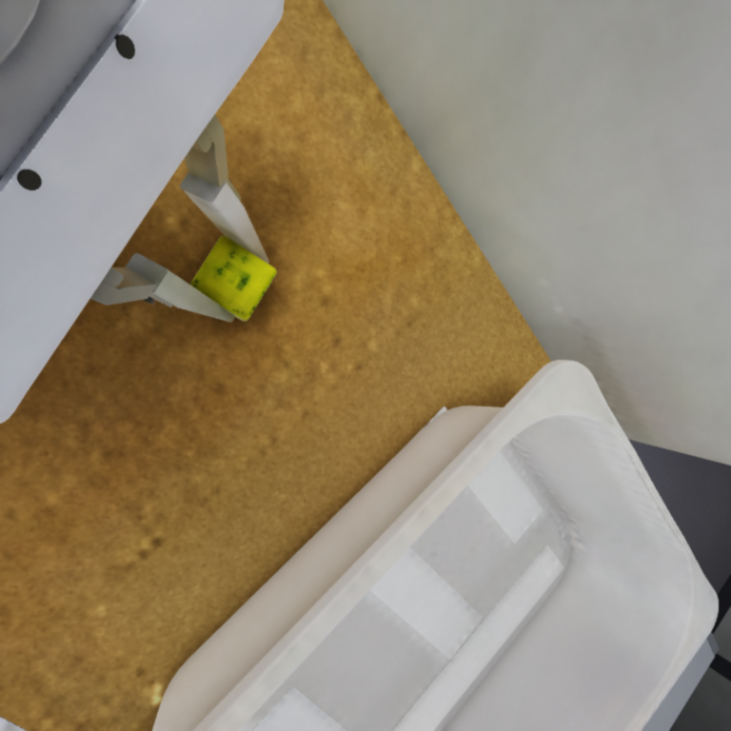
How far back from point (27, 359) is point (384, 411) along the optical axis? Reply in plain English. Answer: Point (384, 411) sits 178 mm further back.
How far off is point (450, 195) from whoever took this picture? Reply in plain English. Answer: Roughly 295 mm from the viewpoint.
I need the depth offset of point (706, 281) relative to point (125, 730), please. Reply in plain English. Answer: -47 mm, approximately.
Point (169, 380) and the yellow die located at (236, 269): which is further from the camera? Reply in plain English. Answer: Point (169, 380) sits farther back.
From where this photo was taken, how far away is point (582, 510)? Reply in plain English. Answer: 335 mm or so.
